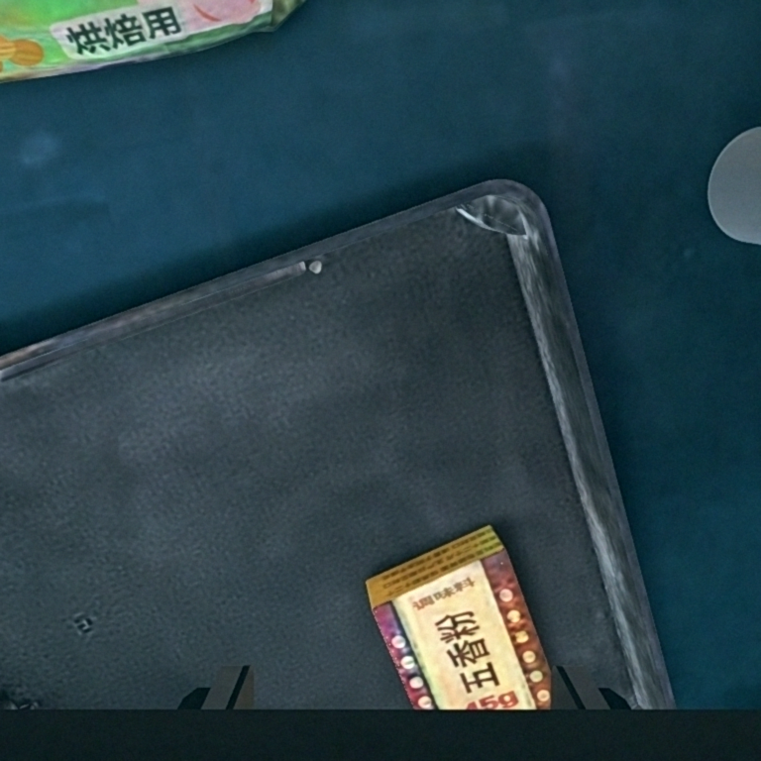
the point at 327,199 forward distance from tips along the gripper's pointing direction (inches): 4.1
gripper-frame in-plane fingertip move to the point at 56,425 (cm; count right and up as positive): (-12.4, 5.2)
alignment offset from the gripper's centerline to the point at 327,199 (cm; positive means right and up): (-2.4, 13.5)
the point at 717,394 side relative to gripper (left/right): right
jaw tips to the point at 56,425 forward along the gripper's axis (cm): 9.9
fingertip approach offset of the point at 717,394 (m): 0.141
